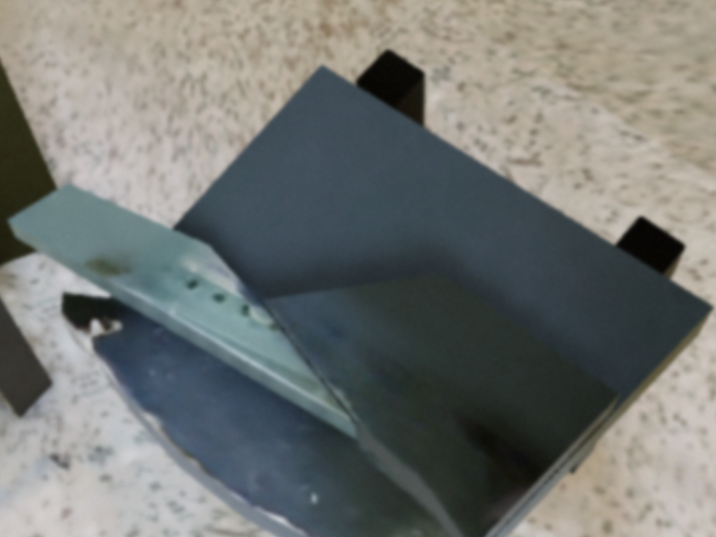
(1) Could you figure out which of the spot at (8,197) and the spot at (565,388) is farther away?
Solution: The spot at (8,197)
(2) Tell me: the spot at (669,46) or the spot at (102,239), which is nearer the camera?
Solution: The spot at (102,239)
(3) Is the spot at (715,98) or the grey-green metal strip at (243,331) the nearer one?
Solution: The grey-green metal strip at (243,331)
